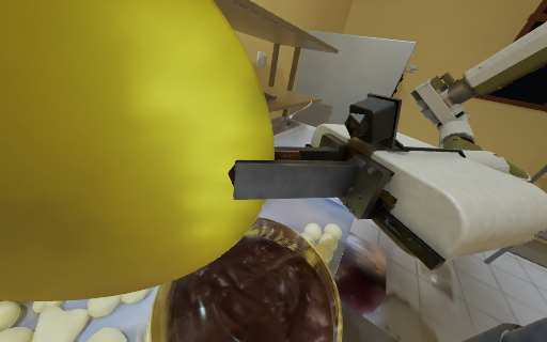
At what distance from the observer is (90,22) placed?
6.2 cm

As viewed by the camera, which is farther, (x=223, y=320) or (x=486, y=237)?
(x=223, y=320)

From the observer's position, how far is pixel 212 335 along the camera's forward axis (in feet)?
0.595

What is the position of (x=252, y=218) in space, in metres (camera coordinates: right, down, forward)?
(-0.016, 0.036, 0.132)

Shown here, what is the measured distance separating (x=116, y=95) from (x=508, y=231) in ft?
0.647

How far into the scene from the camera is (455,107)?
0.450 meters

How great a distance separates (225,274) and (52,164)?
219 millimetres

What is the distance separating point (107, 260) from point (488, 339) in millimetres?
509

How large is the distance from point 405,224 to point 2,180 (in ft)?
0.663

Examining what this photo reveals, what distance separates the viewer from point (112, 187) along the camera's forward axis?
3.65 inches

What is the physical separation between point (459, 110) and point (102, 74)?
67.2 cm

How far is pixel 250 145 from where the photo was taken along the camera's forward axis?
10.2 centimetres

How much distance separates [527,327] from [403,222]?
1.208 ft

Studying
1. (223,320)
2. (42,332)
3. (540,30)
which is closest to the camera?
(223,320)

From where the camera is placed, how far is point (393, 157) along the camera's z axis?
0.119 m

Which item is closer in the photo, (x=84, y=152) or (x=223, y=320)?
(x=84, y=152)

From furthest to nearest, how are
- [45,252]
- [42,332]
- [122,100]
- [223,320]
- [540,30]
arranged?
[540,30] > [42,332] > [223,320] > [45,252] > [122,100]

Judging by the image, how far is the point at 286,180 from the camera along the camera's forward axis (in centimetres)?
11.2

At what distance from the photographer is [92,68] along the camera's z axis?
68 mm

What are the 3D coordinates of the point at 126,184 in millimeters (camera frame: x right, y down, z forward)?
(-78, 7, 94)

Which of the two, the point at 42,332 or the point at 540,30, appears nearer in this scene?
the point at 42,332

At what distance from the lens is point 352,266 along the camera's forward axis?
134.3 cm

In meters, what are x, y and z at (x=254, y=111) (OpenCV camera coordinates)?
(-0.010, -0.031, 0.093)
